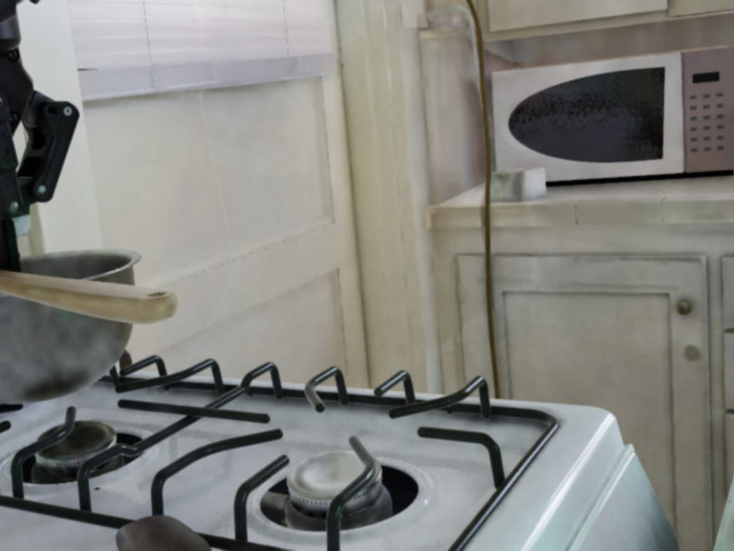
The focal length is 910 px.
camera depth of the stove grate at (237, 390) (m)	0.7
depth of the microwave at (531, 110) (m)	1.9
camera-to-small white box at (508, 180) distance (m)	1.8
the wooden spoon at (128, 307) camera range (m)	0.4
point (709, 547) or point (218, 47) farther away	point (709, 547)
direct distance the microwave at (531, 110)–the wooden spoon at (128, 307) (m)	1.6
